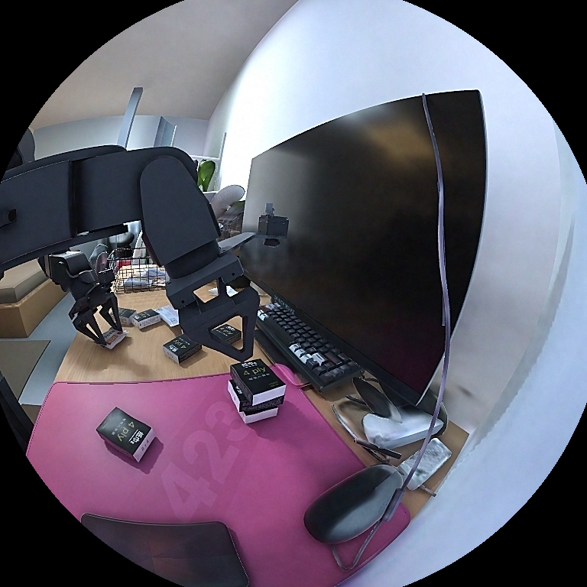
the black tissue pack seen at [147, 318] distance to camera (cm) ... 41.3
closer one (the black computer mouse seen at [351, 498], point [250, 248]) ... black computer mouse seen at [351, 498]
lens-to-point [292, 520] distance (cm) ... 12.6
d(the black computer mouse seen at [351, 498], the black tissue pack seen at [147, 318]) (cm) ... 49.9
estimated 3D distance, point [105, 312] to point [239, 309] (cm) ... 41.6
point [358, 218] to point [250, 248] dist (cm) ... 34.5
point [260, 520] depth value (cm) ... 12.2
